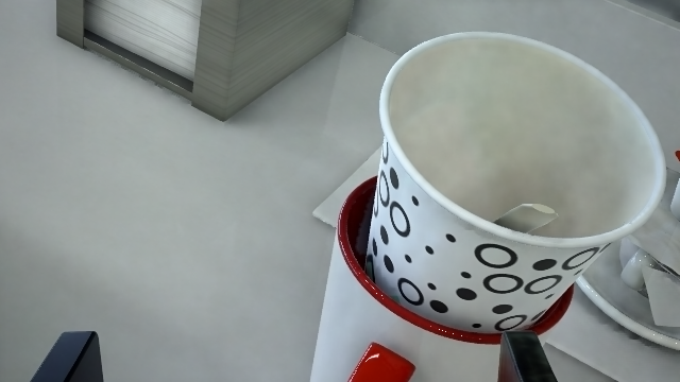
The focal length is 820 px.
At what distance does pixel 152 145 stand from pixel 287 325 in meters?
0.152

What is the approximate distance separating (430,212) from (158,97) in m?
0.330

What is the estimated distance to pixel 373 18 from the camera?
62.4 centimetres

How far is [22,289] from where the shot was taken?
15.12 inches

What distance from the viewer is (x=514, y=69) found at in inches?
11.09

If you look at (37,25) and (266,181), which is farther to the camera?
(37,25)

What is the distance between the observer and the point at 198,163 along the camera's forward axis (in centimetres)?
48.0

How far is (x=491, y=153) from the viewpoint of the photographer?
0.307 m

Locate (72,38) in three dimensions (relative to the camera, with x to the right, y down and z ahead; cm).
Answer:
(-17.9, -10.2, 54.6)

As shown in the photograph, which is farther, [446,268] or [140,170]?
[140,170]

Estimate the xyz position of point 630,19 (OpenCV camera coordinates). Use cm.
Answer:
(18.9, -11.1, 53.0)

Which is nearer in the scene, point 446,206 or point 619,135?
point 446,206

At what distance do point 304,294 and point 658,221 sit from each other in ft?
0.628

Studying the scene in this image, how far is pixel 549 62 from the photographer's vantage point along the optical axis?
0.276 m

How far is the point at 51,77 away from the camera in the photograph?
0.515 metres

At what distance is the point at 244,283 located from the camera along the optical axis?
1.361 feet
